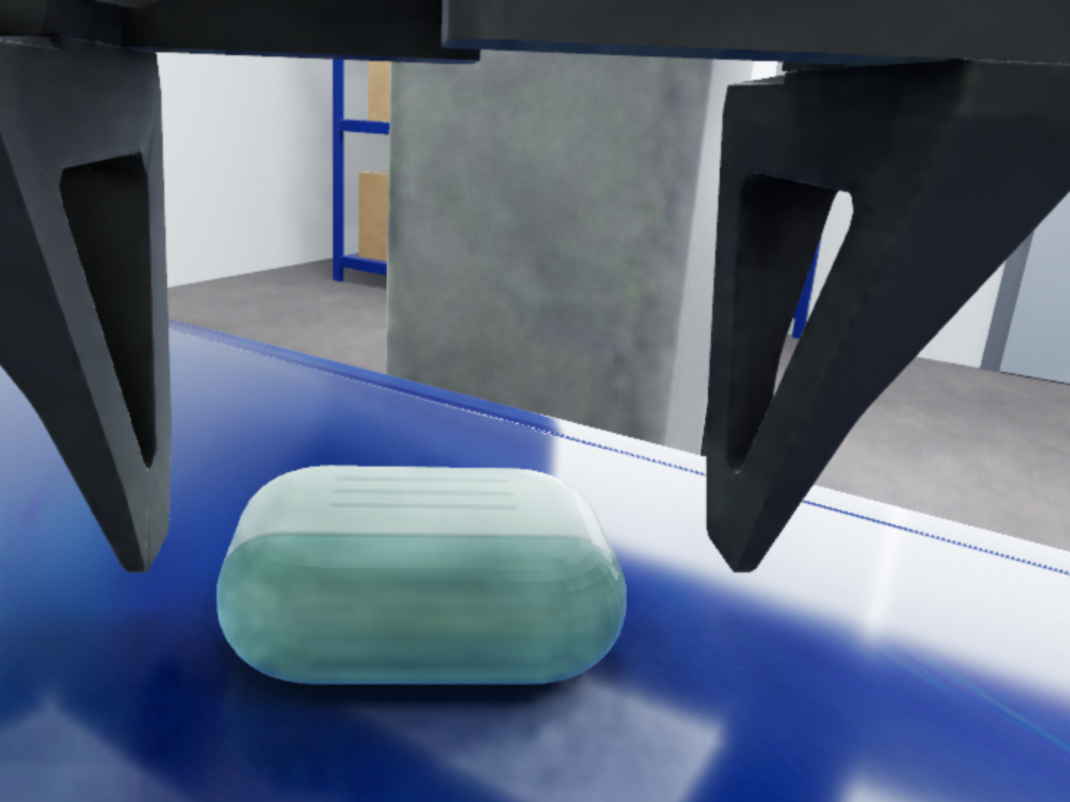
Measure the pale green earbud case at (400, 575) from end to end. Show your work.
True size ≈ 5.7 cm
Opposite edges: (219, 575), (623, 575)
Size in pixels = 623 - 219 = 404 px
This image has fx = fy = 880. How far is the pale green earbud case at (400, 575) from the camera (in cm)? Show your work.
Depth = focal length × true size / size in pixels = 880 × 5.7 / 404 = 12.4 cm
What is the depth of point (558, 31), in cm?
8.5
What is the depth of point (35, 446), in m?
0.204
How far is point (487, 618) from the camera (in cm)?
11.8
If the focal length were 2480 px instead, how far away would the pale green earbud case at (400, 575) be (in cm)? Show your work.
Depth = focal length × true size / size in pixels = 2480 × 5.7 / 404 = 35.0 cm
